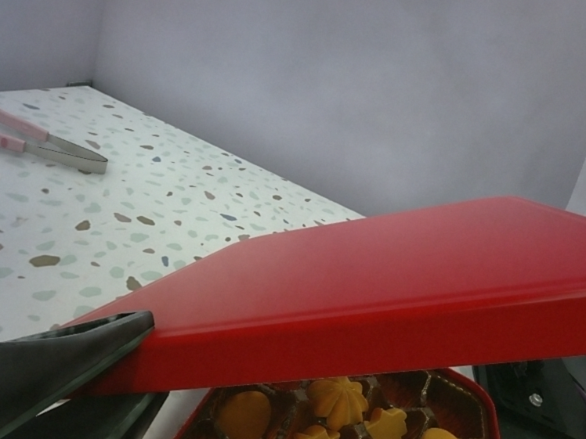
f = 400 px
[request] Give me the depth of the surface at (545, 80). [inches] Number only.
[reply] 23
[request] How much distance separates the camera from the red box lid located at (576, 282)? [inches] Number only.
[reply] 3
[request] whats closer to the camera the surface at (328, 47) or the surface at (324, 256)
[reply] surface at (324, 256)
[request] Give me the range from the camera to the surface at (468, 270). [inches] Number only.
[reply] 4
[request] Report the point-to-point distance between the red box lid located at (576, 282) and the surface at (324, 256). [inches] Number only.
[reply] 4
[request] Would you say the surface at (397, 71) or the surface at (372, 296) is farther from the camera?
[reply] surface at (397, 71)
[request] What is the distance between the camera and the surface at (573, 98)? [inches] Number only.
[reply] 23
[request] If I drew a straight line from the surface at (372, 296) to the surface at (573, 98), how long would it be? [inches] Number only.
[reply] 27
